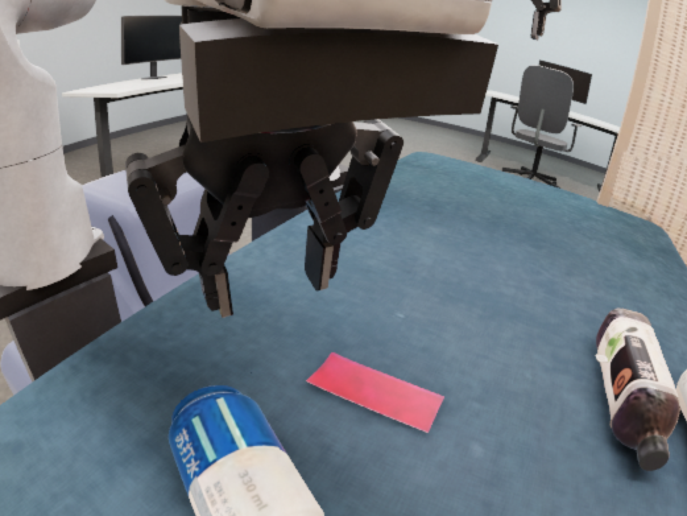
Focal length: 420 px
Input: Report the depth value at the red paper strip near (418, 409). In centimeters, please. A rough figure will do.
Output: 33
Input: depth from camera for the spot at (599, 494)
In centimeters, please. A rough figure will do.
Output: 25
Input: Is the spot at (464, 211) out past 40 centimeters from the camera?
Output: Yes.
